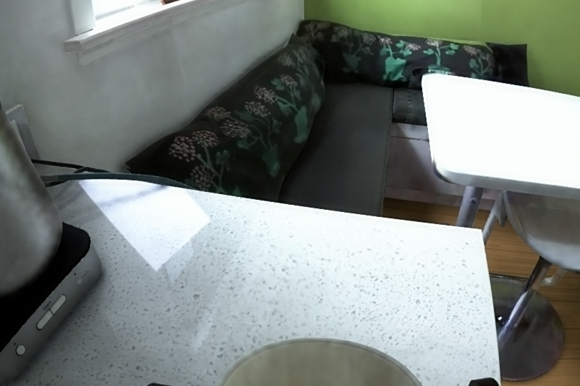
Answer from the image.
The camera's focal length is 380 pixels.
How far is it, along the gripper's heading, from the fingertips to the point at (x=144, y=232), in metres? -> About 0.266 metres
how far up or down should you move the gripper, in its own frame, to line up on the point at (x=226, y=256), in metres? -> Down by 0.104 metres
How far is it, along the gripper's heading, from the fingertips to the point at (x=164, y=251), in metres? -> About 0.239 metres
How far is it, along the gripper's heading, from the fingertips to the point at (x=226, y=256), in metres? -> About 0.233 metres
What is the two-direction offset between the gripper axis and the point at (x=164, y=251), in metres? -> Left by 0.141 metres; down by 0.103 metres
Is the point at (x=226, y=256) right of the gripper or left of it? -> Left
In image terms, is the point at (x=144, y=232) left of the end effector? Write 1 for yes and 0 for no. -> 1
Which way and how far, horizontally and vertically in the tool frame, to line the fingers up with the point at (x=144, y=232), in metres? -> Left by 0.173 metres; down by 0.098 metres
